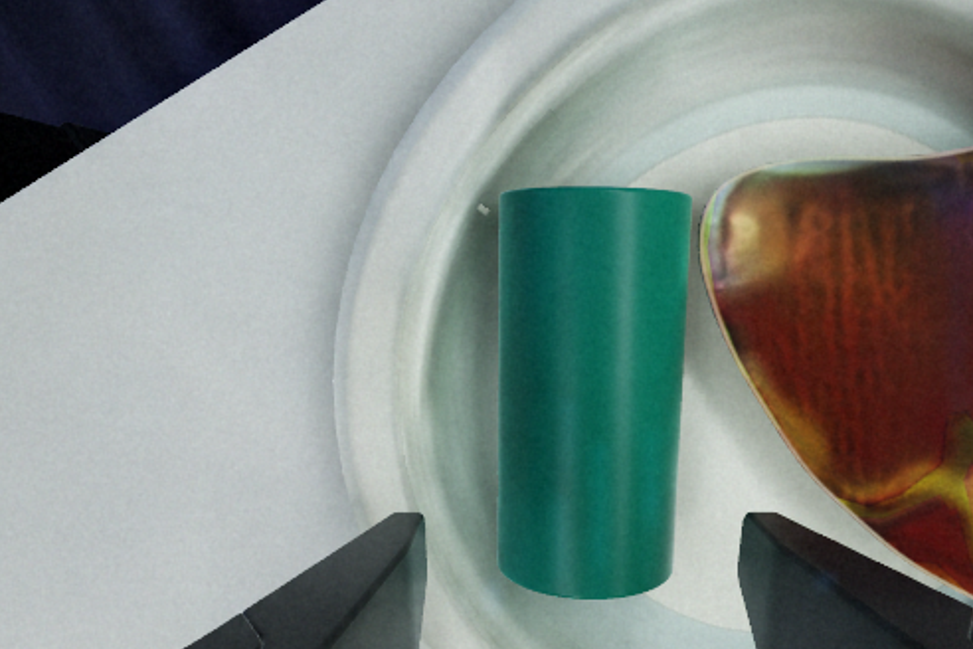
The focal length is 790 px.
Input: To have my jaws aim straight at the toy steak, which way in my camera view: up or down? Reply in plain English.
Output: Aiming the end effector at the toy steak requires, in the camera image, a move up.
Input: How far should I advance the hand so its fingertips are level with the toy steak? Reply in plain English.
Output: The approach depth from the fingertips to the toy steak is about 17 millimetres.
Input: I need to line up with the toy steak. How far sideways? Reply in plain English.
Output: Measured left/right from the fingertips, the toy steak sits 60 millimetres to the right.
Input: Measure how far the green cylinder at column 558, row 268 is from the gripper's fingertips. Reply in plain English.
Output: Distance from the fingertips to the green cylinder: 39 millimetres.
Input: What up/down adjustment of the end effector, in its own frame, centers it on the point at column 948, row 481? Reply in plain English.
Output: Aligning the fingers with the point at column 948, row 481, as seen in the wrist camera, takes a vertical move of 2 millimetres up.
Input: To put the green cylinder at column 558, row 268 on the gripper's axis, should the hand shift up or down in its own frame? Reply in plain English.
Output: In the gripper's own frame, pointing straight at the green cylinder at column 558, row 268 requires the gripper to move up.
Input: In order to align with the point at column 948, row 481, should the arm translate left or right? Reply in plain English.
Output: Relative to my fingers, the point at column 948, row 481 is on my right.
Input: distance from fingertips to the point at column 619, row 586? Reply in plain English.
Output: Straight-line range from the fingertips to the point at column 619, row 586: 13 millimetres.
